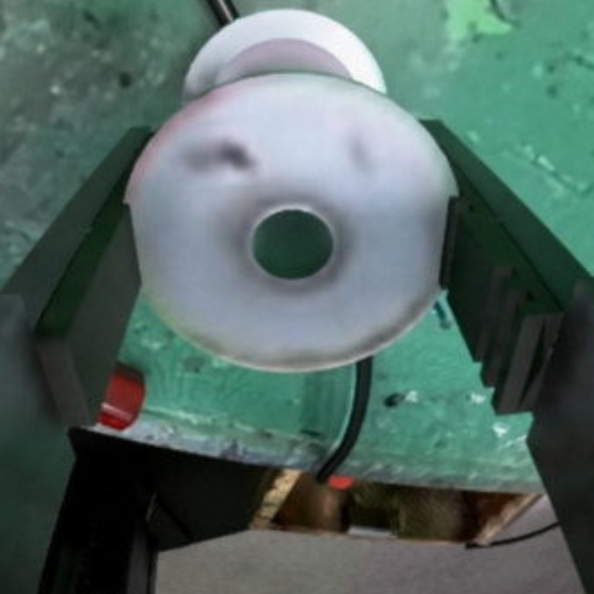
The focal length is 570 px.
the white spool @ (x=335, y=212) ↔ the surface at (x=134, y=16) distance (metres):
0.124
the surface at (x=134, y=16) depth value (metres):
0.152
the white spool @ (x=335, y=212) depth (from camera) (metres):
0.067
range to the surface at (x=515, y=395) (metres):
0.051
